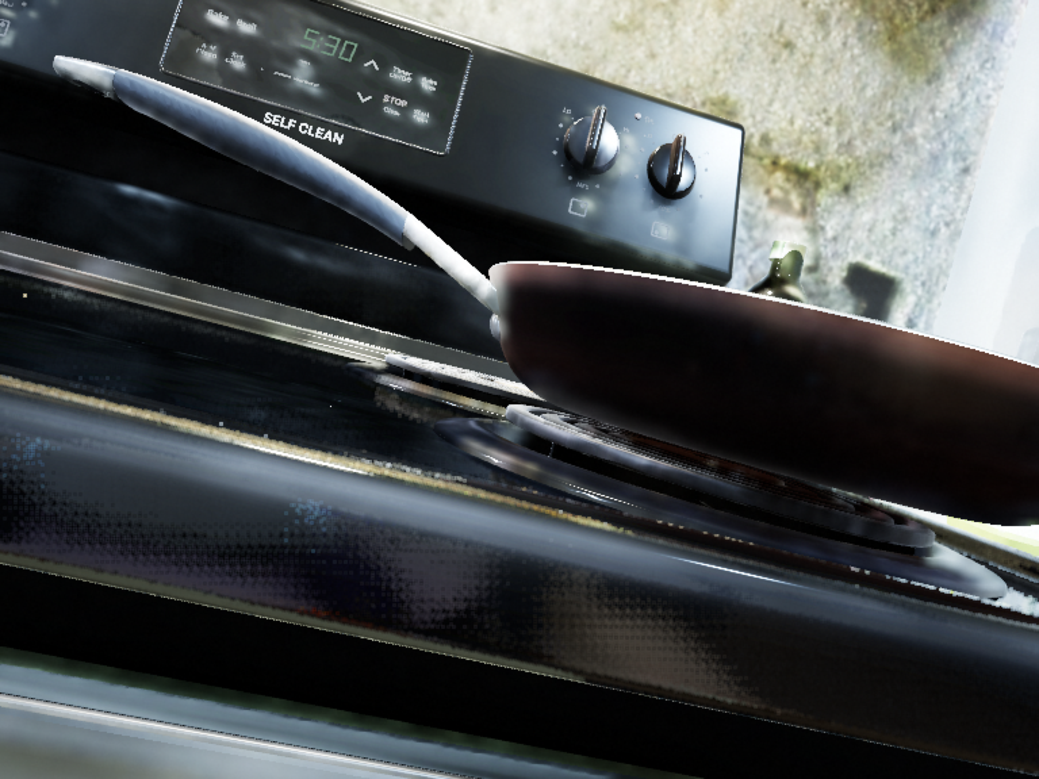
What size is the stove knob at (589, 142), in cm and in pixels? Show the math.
Actual span ≈ 4.8 cm
Edge pixels: (580, 119), (602, 172)
Span in pixels = √((602 − 580)² + (172 − 119)²) = 57 px
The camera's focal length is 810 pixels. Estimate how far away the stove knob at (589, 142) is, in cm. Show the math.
Depth = focal length × actual span / span in pixels = 810 × 4.8 / 57 = 68.2 cm
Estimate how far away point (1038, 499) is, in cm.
20.1
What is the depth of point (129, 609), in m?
0.133
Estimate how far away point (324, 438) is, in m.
0.189
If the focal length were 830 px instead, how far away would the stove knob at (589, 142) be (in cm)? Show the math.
Depth = focal length × actual span / span in pixels = 830 × 4.8 / 57 = 69.9 cm
